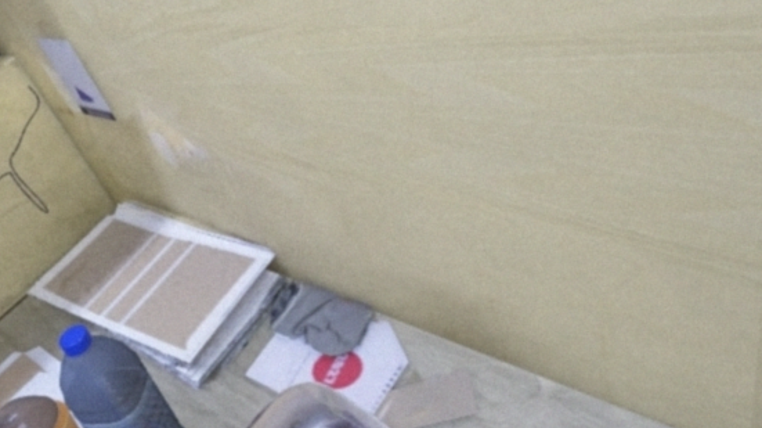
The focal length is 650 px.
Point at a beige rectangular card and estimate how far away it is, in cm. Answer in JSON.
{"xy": [445, 396], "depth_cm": 77.3}
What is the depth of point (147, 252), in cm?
111.8
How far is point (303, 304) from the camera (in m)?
0.960
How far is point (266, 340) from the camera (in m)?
0.945
